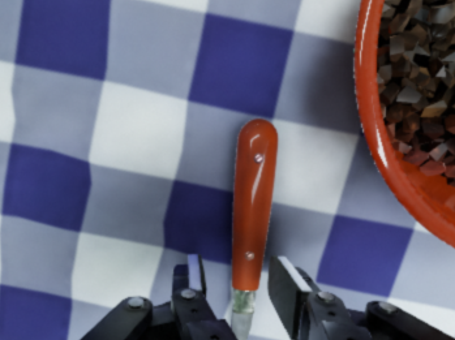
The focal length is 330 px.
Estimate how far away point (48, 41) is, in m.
0.159
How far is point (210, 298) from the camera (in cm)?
18.8
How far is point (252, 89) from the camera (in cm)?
16.1
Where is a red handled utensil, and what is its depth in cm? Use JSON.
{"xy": [265, 156], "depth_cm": 15.6}
